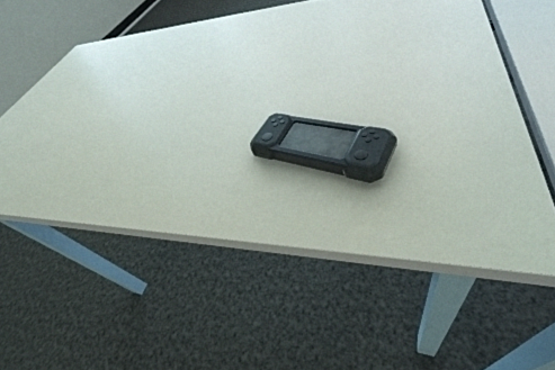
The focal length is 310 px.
the black handheld controller end-to-end length - 198mm
distance from camera to the black handheld controller - 416mm
